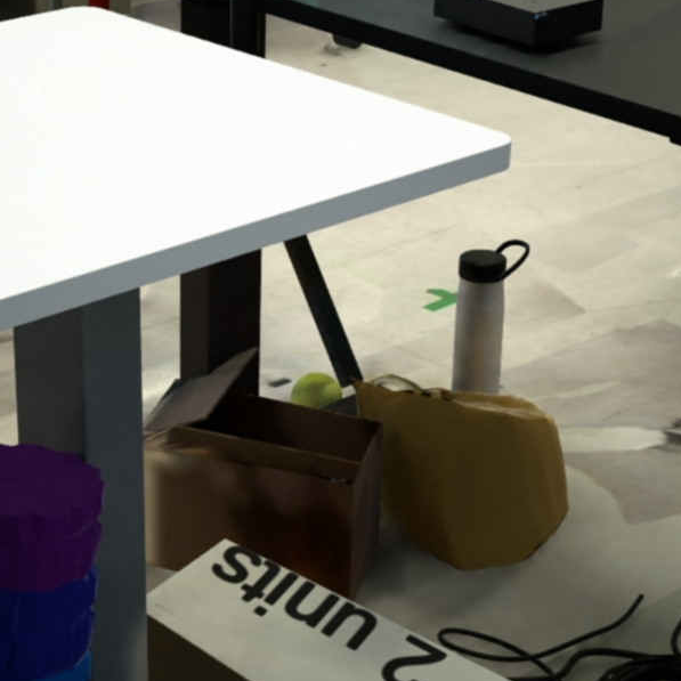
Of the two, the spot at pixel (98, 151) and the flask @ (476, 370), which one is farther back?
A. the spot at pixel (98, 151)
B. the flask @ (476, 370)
B. the flask @ (476, 370)
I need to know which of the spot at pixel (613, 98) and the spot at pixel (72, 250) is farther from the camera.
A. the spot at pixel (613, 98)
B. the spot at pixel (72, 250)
A. the spot at pixel (613, 98)
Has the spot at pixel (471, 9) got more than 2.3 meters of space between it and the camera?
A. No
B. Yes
A. No
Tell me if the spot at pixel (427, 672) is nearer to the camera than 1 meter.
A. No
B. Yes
A. No
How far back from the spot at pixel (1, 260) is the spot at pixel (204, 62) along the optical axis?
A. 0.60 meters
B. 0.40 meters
B. 0.40 meters
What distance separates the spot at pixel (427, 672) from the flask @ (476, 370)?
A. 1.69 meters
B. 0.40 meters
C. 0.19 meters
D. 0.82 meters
D. 0.82 meters
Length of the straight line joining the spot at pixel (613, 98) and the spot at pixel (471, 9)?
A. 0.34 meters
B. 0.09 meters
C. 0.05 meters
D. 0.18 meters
D. 0.18 meters
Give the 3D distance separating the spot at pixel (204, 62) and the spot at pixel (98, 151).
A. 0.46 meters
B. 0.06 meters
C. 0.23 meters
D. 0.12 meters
C. 0.23 meters
